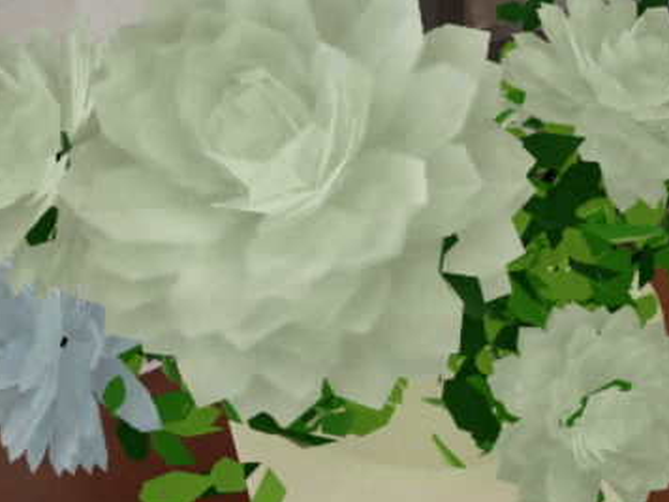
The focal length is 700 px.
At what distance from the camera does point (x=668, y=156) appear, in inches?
4.1

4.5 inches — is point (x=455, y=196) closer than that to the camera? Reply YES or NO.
YES

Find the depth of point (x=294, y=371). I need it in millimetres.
68

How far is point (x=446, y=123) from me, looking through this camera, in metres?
0.070

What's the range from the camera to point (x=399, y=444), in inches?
5.6

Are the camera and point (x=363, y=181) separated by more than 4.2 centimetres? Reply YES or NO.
YES

